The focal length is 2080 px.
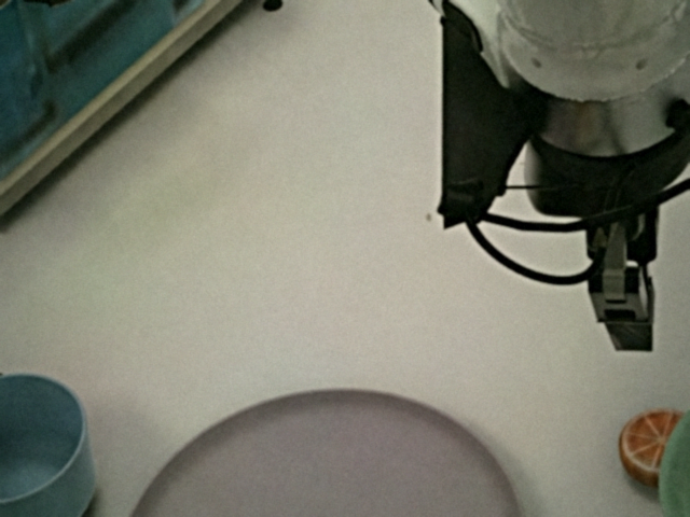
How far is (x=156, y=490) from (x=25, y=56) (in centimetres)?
35.6

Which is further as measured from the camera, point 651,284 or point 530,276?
point 651,284

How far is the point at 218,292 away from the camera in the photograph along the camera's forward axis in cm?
151.7

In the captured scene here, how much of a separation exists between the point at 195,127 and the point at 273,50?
101 mm

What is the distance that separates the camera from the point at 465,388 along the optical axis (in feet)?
4.672

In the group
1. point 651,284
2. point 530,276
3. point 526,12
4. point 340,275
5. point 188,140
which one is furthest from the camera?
point 188,140

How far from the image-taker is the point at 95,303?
5.011 feet

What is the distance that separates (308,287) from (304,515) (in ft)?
0.672

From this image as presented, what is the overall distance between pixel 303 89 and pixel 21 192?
23.8cm

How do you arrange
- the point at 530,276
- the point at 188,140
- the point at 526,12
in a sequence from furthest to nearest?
the point at 188,140 → the point at 530,276 → the point at 526,12

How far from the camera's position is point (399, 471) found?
1379 millimetres

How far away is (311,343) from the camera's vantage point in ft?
4.827

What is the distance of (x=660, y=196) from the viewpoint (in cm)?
85.5

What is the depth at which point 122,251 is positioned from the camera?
5.115ft

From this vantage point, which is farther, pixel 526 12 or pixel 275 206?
pixel 275 206

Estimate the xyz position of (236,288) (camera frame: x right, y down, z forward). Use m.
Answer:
(-0.079, 0.022, 1.517)

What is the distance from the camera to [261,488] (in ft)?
4.547

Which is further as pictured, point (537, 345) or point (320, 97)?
point (320, 97)

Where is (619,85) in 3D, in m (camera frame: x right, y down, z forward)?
(0.113, -0.071, 0.859)

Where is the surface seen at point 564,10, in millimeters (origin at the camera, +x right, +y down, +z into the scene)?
(86, -97, 813)

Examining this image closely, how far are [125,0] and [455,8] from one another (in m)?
0.708

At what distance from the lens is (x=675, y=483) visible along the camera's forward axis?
1229mm

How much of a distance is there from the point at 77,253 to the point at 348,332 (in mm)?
230
